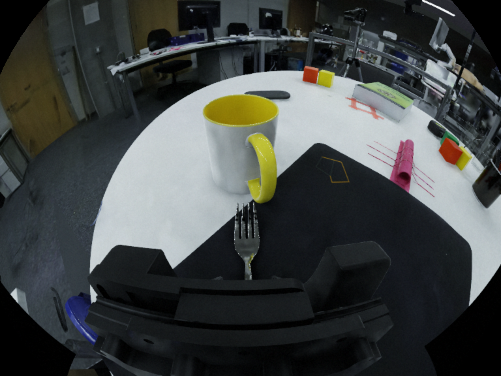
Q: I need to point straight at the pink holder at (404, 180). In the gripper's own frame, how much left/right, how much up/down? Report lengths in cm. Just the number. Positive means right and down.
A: (27.2, -4.7)
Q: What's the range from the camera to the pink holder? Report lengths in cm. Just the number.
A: 25.2
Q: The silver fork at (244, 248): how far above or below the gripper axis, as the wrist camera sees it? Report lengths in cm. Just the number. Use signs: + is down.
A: -0.5
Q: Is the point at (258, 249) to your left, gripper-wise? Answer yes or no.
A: no
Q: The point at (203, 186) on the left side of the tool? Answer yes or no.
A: yes
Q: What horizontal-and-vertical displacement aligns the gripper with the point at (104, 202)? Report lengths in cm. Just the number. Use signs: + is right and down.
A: (-20.9, -2.7)
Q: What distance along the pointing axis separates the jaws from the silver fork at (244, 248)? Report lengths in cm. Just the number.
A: 3.8
